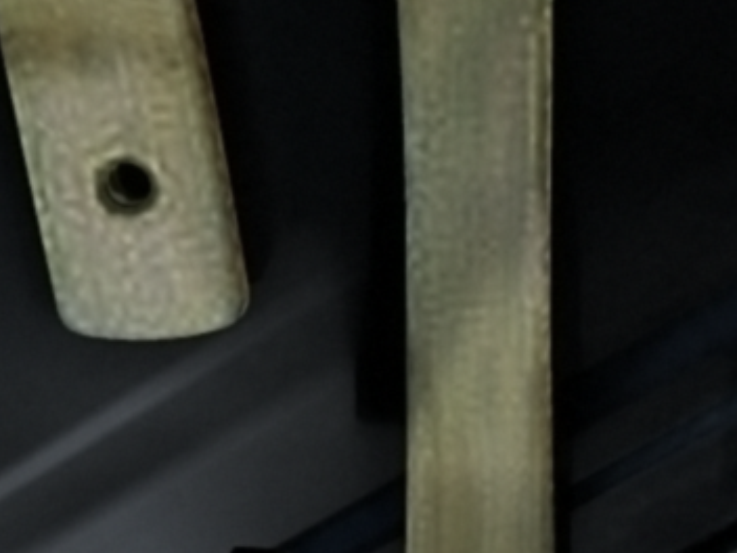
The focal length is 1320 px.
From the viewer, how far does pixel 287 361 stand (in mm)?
194

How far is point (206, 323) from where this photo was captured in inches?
7.14

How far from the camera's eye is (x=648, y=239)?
0.603ft

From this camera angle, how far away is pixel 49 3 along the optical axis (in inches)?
6.74

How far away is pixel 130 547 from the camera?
0.207 meters

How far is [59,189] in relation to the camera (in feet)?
0.584

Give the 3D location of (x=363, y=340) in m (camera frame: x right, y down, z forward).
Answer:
(0.000, 0.009, 0.192)

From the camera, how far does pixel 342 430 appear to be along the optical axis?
0.649ft

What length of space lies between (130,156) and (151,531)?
6.2 cm

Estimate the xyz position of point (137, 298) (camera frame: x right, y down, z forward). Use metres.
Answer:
(-0.031, 0.003, 0.181)

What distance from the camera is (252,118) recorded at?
18.2 cm

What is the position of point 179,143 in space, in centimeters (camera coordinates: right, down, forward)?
(-2.4, -1.7, 17.5)

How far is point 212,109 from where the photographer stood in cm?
17.5
